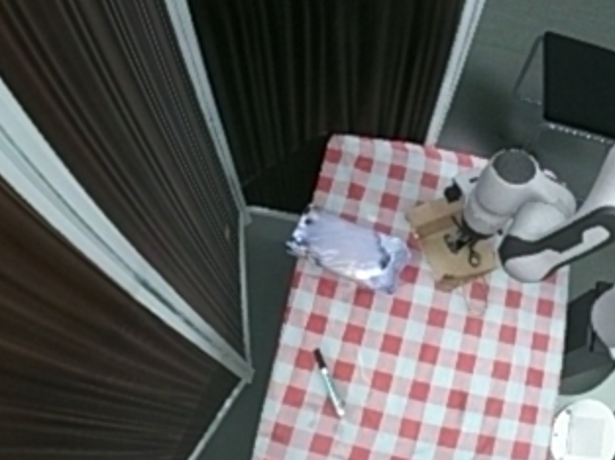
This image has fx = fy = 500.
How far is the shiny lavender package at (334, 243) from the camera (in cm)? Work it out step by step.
Actual span: about 24.0 cm
Opposite edges: (296, 228), (400, 270)
Span in the image = sqrt((400 - 296)^2 + (270 - 228)^2) = 112 px
Distance from the camera = focal length * actual span / span in the image = 500 * 24.0 / 112 = 107.1 cm
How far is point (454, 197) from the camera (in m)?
0.932
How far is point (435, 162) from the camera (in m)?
1.212
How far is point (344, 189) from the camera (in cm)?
117.2
